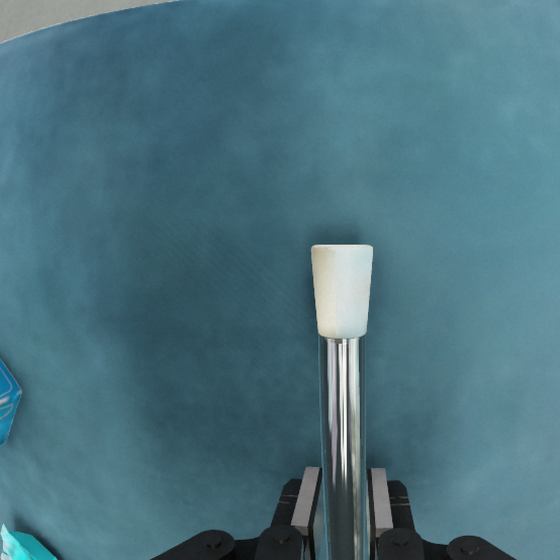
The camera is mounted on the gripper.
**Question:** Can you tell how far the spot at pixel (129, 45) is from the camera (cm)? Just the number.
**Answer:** 15.1

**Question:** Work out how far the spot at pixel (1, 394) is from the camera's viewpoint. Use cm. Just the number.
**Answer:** 16.9

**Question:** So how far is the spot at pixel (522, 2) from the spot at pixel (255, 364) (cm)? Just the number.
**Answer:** 18.7

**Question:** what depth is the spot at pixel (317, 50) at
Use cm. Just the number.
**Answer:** 13.4

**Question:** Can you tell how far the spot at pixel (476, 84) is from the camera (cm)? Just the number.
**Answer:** 12.3

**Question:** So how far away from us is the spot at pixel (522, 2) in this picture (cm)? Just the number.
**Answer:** 11.3

